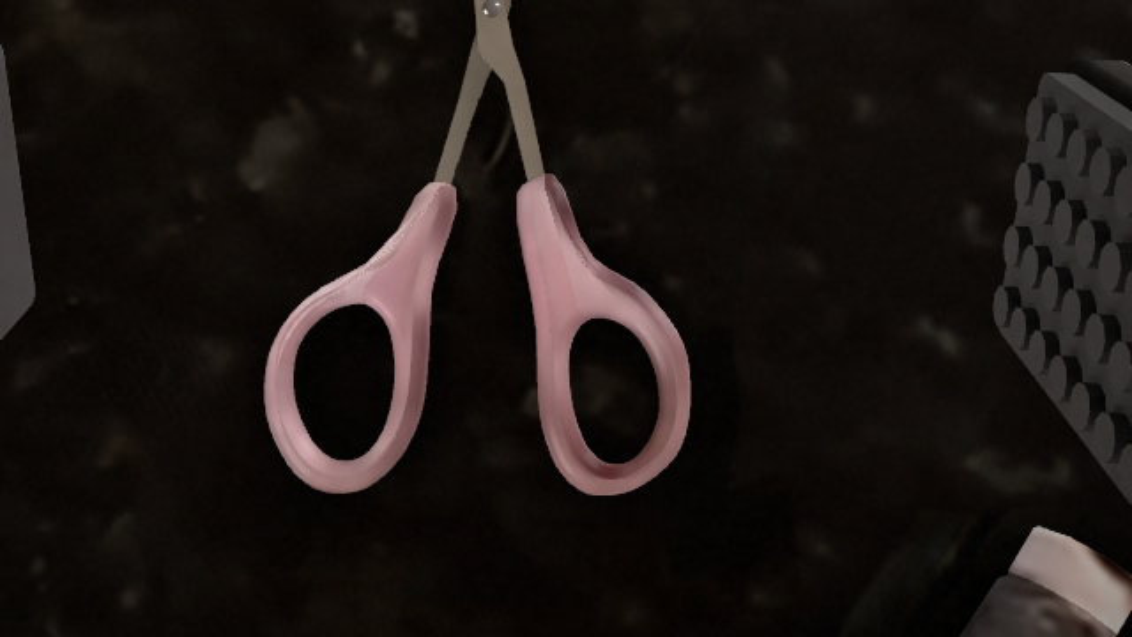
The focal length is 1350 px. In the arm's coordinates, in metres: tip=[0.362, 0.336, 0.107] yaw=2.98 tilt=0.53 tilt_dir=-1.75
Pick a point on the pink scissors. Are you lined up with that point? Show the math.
Pink scissors: at (566, 282)
Going straight down, the gripper lands at: (515, 272)
Error right in the image ≈ 0.006 m
Error up in the image ≈ -0.002 m
Image right, in the arm's axes = (cos(yaw), sin(yaw)) = (cos(2.98), sin(2.98)) = (-0.987, 0.161)
Image up, in the arm's axes = (-sin(yaw), cos(yaw)) = (-0.161, -0.987)
Move = error right × image right + error up × image up = 0.006 × (-0.987, 0.161) + (-0.002) × (-0.161, -0.987) = (-0.006, 0.003) m
New position = tip + move = (0.362, 0.336) + (-0.006, 0.003) = (0.356, 0.339) m
Length of the move = √((-0.006)² + 0.003²) = 0.007 m
Lined up (within 0.02 m)? 0.007 < 0.02, so yes
